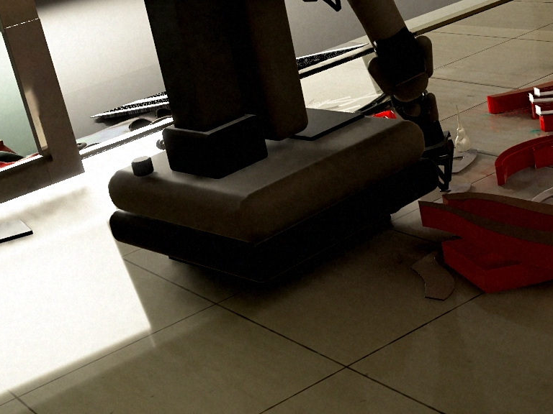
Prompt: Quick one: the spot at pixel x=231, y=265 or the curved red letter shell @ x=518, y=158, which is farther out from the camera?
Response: The curved red letter shell @ x=518, y=158, by depth.

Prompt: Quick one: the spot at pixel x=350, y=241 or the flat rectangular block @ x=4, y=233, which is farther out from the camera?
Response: The flat rectangular block @ x=4, y=233, by depth.

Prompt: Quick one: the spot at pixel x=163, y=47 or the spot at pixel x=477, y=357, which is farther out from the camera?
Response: The spot at pixel x=163, y=47, by depth.

